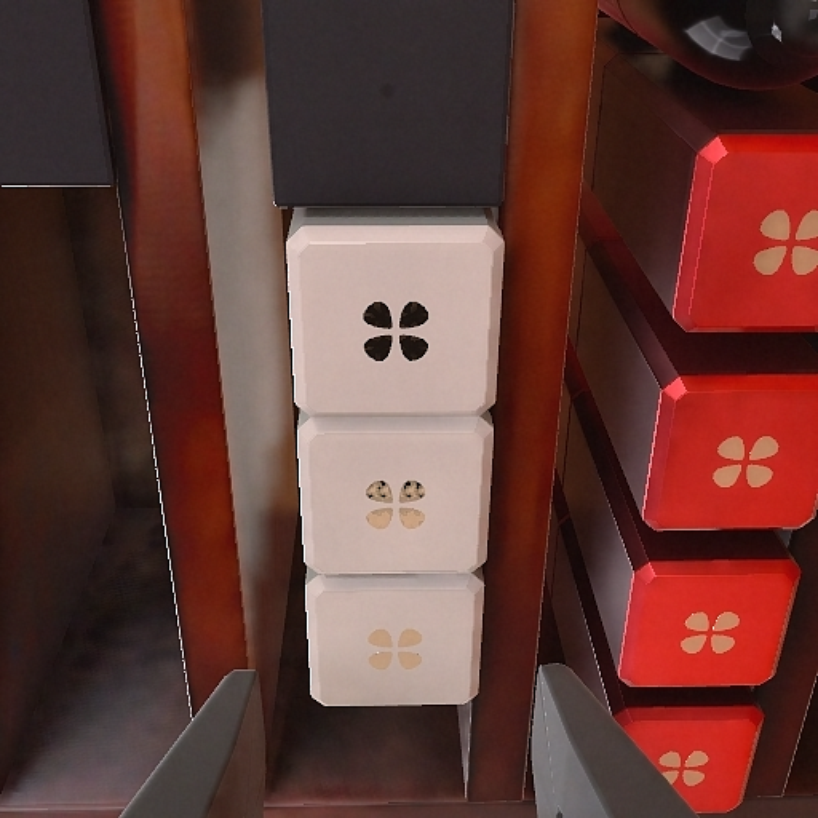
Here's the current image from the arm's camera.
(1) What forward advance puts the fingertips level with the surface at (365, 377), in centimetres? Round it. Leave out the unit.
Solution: 1
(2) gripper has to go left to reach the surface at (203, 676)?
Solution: yes
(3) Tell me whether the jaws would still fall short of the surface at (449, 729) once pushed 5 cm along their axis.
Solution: no
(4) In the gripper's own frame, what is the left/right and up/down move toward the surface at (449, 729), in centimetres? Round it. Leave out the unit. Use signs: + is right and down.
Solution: (1, 4)
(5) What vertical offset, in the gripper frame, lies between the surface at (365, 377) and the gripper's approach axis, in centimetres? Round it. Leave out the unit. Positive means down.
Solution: -4
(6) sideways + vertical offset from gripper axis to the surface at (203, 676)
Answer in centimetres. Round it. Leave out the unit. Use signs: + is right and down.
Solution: (-3, 1)
